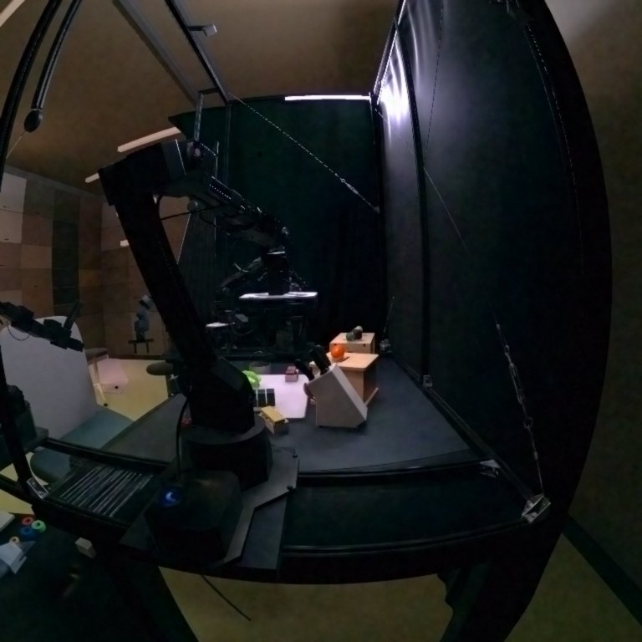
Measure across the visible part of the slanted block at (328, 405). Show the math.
True size ~ 10.5 cm
Endpoints: (315, 415), (354, 389)
Size in the image = sqrt((354 - 315)**2 + (415 - 389)**2) = 47 px
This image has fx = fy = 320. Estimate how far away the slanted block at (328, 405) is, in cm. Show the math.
Depth = focal length * true size / size in the image = 320 * 10.5 / 47 = 71.5 cm
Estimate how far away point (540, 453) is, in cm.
35.1
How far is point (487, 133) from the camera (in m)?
0.45
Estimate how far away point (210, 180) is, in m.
0.32
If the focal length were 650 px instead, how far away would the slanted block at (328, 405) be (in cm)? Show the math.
Depth = focal length * true size / size in the image = 650 * 10.5 / 47 = 145.2 cm
